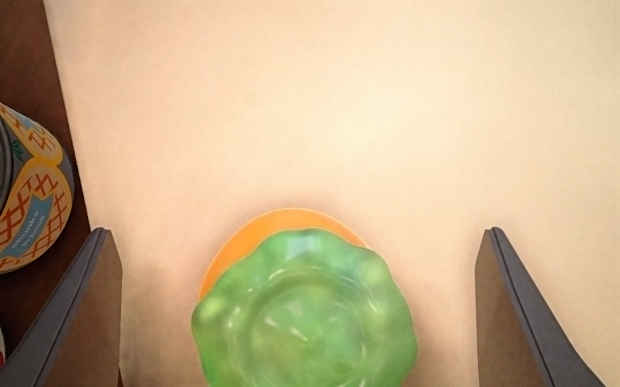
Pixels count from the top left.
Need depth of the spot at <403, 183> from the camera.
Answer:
That's 4.9 inches.
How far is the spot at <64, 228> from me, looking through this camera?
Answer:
Estimated at 8.6 inches.
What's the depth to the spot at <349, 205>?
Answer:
Around 4.9 inches.
